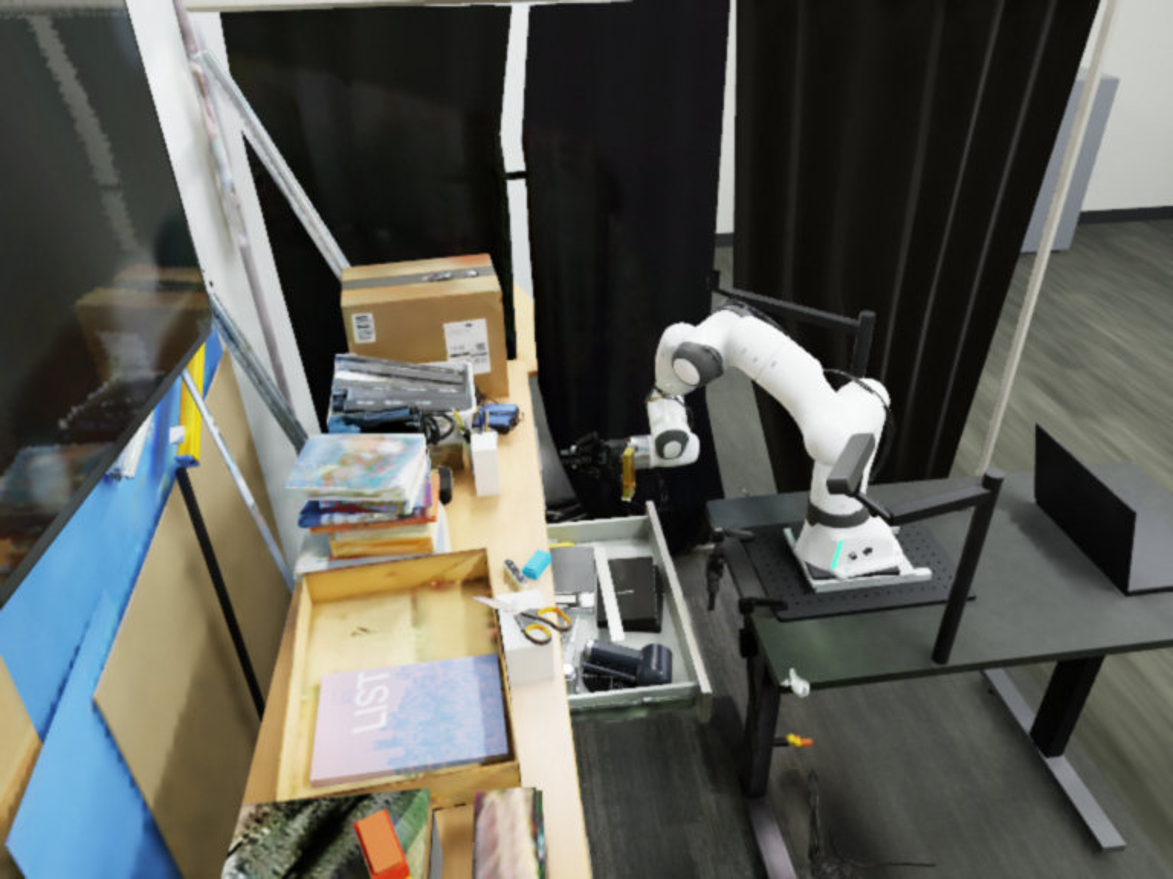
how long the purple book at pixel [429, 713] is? Approximately 30 cm.
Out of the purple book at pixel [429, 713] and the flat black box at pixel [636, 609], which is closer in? The purple book.
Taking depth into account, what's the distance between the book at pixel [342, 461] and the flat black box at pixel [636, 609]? Approximately 66 cm.
